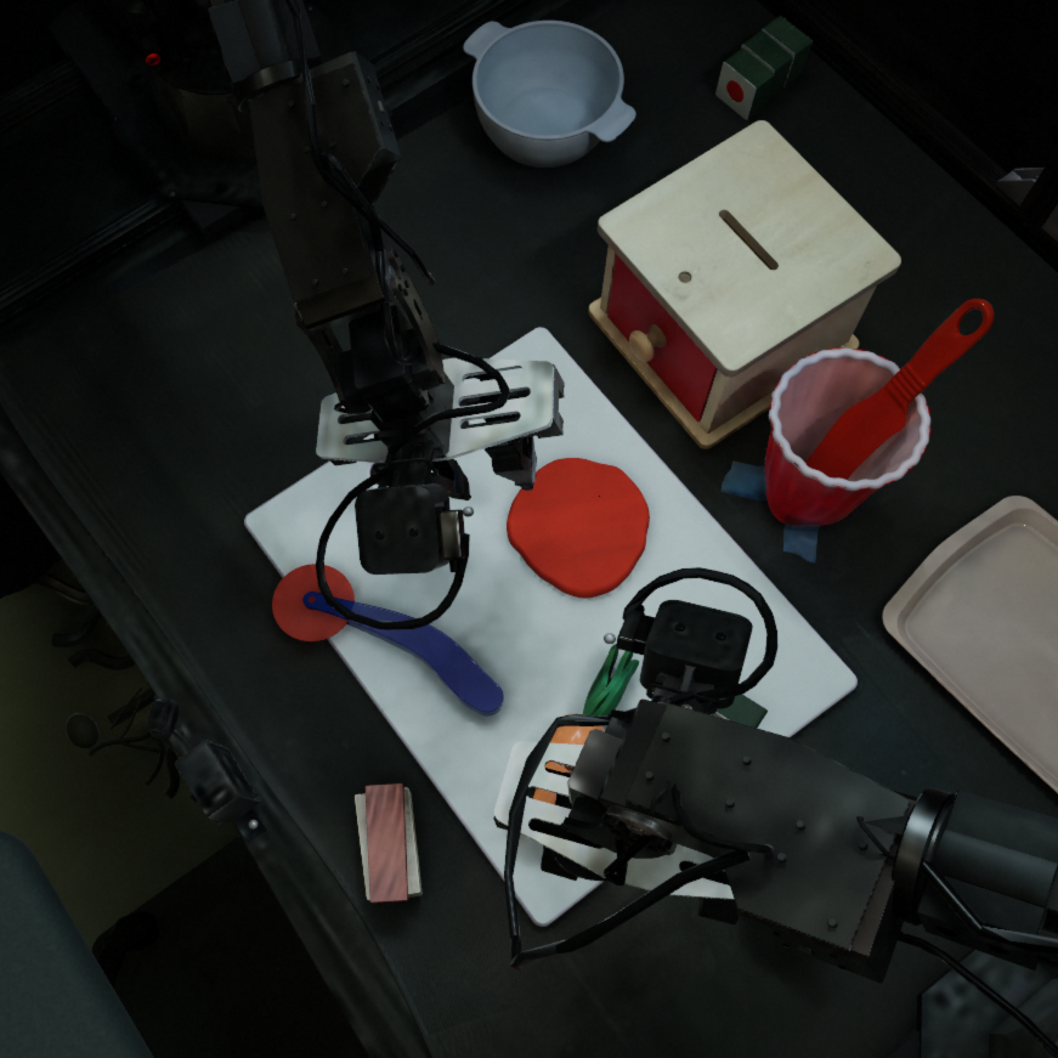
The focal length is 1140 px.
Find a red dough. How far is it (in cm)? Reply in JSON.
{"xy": [597, 538], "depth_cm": 80.8}
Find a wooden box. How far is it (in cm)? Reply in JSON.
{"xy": [765, 296], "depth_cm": 75.8}
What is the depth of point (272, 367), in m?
0.89
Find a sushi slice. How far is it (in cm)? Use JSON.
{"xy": [741, 78], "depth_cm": 90.7}
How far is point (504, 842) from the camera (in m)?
0.75
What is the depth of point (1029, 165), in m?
0.88
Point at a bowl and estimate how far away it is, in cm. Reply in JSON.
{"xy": [538, 102], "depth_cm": 95.1}
